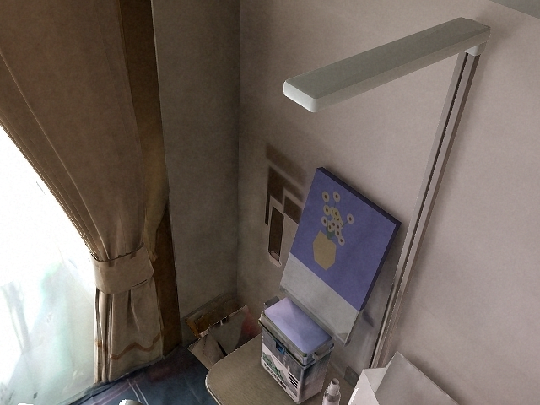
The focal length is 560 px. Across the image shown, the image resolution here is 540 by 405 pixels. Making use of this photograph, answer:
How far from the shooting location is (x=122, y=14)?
897mm

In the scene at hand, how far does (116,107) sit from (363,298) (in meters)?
0.550

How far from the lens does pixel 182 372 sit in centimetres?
150.2

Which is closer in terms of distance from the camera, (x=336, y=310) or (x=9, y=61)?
(x=9, y=61)

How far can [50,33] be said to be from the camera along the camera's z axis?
816 mm

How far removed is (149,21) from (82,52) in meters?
0.146

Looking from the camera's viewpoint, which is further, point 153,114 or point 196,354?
point 196,354

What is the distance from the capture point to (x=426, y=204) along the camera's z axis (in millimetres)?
850

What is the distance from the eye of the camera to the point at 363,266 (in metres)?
0.995

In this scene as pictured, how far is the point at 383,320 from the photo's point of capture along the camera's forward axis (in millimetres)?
1051

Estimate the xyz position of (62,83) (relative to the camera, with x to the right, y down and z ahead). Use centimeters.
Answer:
(-32.5, -18.5, 87.0)

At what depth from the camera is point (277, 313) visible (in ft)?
3.724

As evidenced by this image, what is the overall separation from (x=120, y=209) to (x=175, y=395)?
2.005 feet

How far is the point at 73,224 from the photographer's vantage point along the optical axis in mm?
1056

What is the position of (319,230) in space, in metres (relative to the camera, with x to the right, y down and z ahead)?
(0.094, 0.054, 1.058)

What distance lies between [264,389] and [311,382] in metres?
0.118

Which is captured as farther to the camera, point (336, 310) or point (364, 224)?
point (336, 310)
